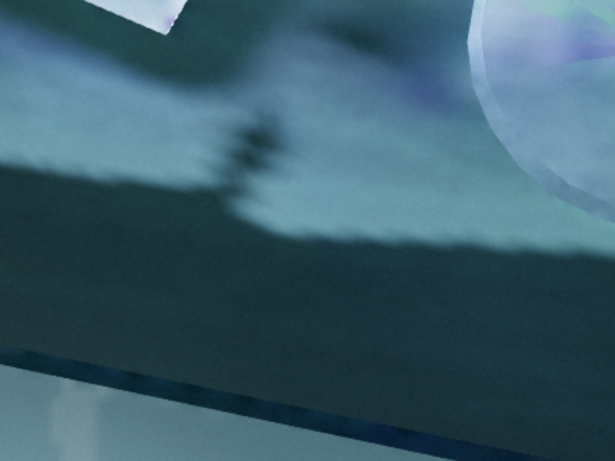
What distance separates the spot at (591, 212) from the camera, in centimetres? Just the number.
Answer: 12.7
What distance separates the spot at (370, 53) from the camera, in centimetres? Just the number.
Answer: 37.5
What distance separates the spot at (215, 142) from the camera, in centimetres? Just the number.
Answer: 44.1
What distance separates the spot at (119, 360) from the camera, in centimetres? Just the number.
Answer: 63.0
What distance separates the spot at (297, 109) from the camera, in centimetres? Just the number.
Answer: 41.0
